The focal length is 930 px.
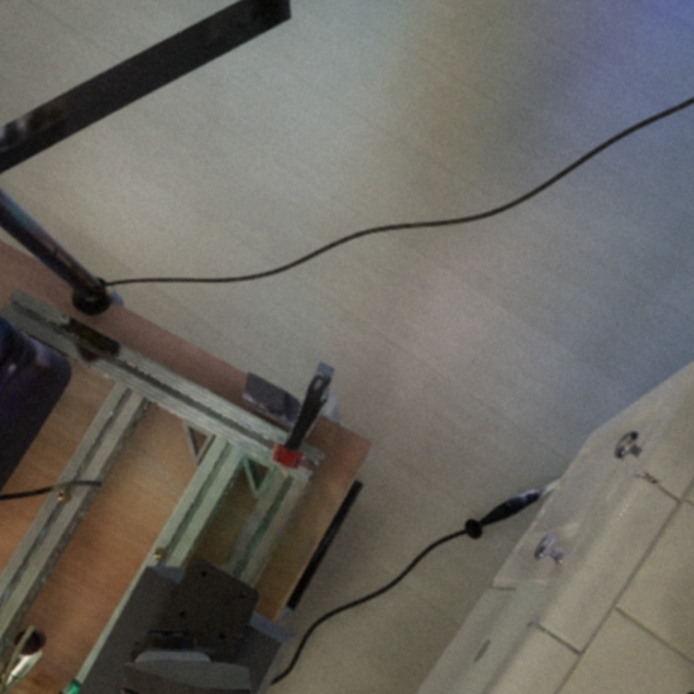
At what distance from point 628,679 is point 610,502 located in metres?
0.152

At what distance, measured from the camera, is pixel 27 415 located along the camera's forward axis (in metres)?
0.997

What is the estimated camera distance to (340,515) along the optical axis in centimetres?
166.4

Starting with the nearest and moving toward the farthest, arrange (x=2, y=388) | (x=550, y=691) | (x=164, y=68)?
1. (x=164, y=68)
2. (x=550, y=691)
3. (x=2, y=388)

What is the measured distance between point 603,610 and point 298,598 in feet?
2.934

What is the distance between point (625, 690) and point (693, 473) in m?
0.193

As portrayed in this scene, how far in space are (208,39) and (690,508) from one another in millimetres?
568

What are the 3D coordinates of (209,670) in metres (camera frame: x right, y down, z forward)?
(-0.067, 0.157, 0.454)

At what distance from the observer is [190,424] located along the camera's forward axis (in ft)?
3.321

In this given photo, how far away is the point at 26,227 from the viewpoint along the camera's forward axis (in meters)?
0.837

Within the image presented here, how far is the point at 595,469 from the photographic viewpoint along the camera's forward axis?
1.282 meters

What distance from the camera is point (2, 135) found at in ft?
2.311

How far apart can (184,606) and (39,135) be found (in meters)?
0.422

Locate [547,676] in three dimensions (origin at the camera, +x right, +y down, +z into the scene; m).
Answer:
(0.168, 0.278, 0.806)

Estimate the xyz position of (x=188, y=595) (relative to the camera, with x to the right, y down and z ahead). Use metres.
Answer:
(-0.141, 0.221, 0.832)

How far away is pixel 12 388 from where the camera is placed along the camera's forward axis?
3.045 ft

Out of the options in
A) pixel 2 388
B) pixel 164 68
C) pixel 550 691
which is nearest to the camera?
pixel 164 68

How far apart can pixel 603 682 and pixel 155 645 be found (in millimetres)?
376

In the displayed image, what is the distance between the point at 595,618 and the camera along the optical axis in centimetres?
81.6

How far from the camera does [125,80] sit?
0.713 metres

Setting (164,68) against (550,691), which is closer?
(164,68)
